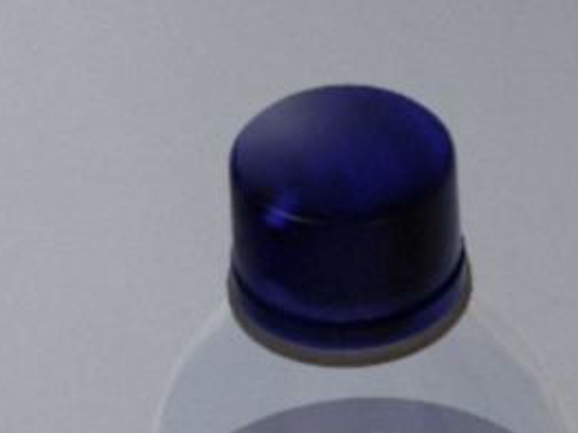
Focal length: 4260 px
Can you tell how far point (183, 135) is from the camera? 0.915 meters.
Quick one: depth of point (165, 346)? Around 0.863 meters.
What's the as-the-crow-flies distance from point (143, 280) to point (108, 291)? Somewhere around 0.008 meters.
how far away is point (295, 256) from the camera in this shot Around 0.546 meters.
